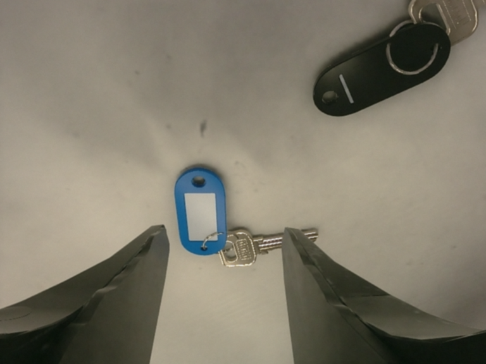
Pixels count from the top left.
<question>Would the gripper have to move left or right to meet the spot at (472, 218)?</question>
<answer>Right, that's it.</answer>
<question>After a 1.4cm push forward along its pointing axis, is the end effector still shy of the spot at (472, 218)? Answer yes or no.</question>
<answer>yes</answer>
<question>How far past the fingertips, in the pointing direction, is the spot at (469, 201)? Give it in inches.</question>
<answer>1.3in.</answer>
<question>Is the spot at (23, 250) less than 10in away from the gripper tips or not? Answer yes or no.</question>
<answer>yes</answer>
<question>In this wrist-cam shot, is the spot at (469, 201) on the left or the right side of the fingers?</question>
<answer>Confirmed: right.</answer>
